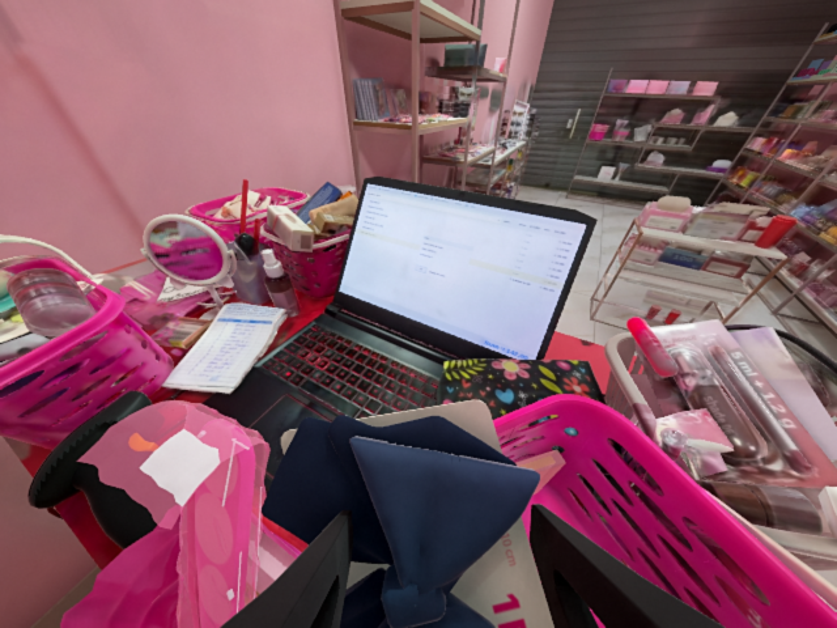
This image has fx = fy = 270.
Gripper-view vertical move to the pink basket near 103,319 - Up.
the pink plastic packaging near 149,454 depth along approach from the fingertips - 3.4 centimeters.
axial distance tip to the white notepad near 228,356 - 30.8 centimeters.
